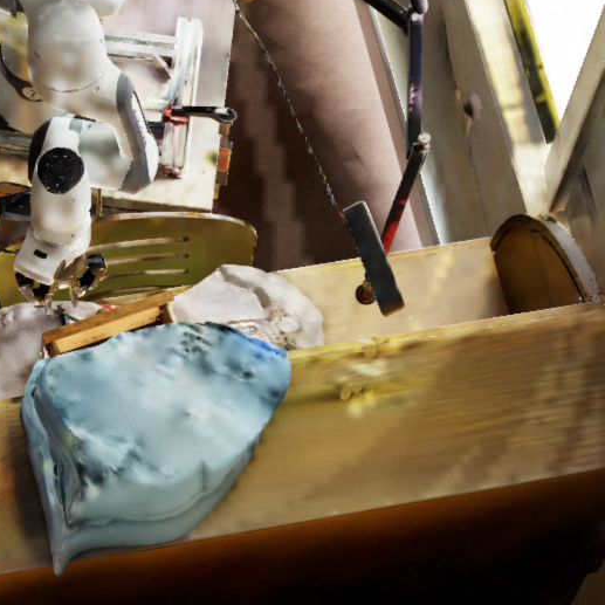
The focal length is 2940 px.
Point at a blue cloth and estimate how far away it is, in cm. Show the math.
Position in the image: (196, 396)
Edges: (33, 473), (286, 390)
Apparent span = sqrt((286 - 33)^2 + (473 - 390)^2) = 266 px
Physical span ≈ 35.7 cm
Depth = focal length * physical span / apparent span = 2940 * 35.7 / 266 = 394.6 cm
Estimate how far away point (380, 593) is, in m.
4.29
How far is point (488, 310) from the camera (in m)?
4.57
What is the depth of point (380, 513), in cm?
398.7
